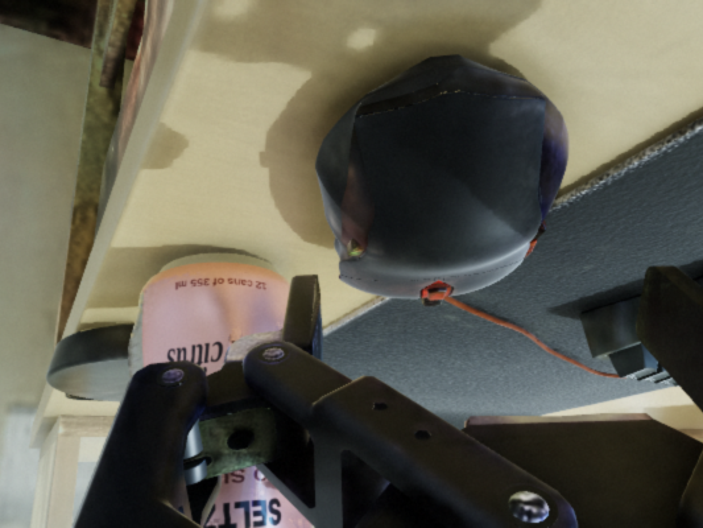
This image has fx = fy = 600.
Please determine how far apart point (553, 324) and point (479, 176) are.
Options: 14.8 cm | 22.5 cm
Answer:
22.5 cm
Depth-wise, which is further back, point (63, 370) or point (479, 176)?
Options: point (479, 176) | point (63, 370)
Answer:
point (63, 370)
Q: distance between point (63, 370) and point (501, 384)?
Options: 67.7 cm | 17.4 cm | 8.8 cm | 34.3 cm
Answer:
34.3 cm
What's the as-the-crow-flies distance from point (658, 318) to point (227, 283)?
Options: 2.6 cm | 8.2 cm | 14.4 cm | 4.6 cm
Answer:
14.4 cm
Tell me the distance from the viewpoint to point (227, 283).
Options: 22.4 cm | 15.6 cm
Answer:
22.4 cm
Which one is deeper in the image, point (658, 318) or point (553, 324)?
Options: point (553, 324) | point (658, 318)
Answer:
point (553, 324)
